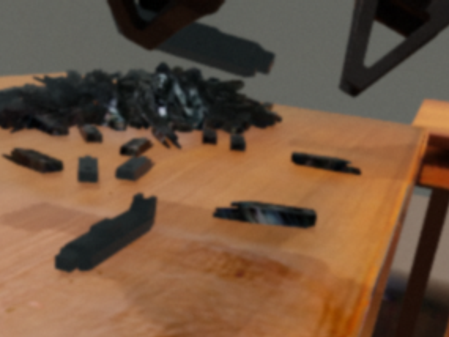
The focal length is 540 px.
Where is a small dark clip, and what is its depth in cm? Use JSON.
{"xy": [282, 216], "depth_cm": 30.2}
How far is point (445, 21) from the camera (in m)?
0.348
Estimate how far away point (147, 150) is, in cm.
44.5
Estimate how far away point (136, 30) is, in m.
0.238
